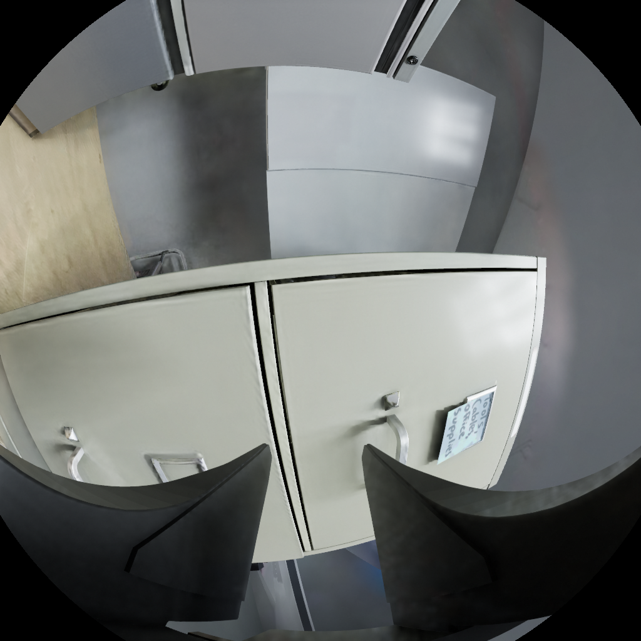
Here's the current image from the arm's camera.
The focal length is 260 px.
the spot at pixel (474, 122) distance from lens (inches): 22.8
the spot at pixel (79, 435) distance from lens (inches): 6.0
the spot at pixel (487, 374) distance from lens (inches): 9.5
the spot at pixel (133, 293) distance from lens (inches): 6.1
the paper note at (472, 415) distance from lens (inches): 9.7
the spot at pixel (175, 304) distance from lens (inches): 6.1
